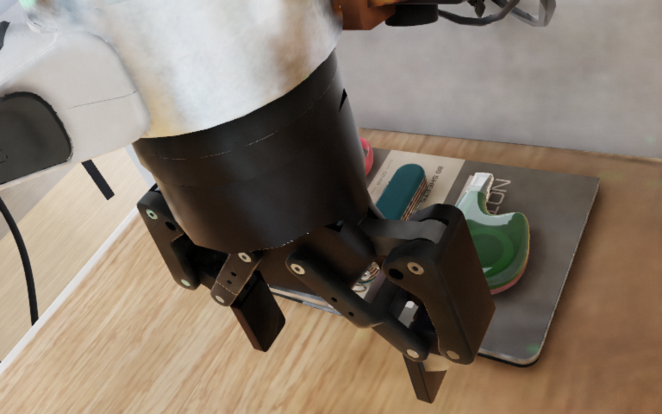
Point (x=85, y=67): more than 30 centimeters from the lens or not? Reply YES or NO.
NO

How far does the camera sit from point (x=60, y=217) in cm? Number only.
180.2

Relative to the camera, is point (x=419, y=379) nearer than point (x=106, y=134)? Reply YES or NO.
NO

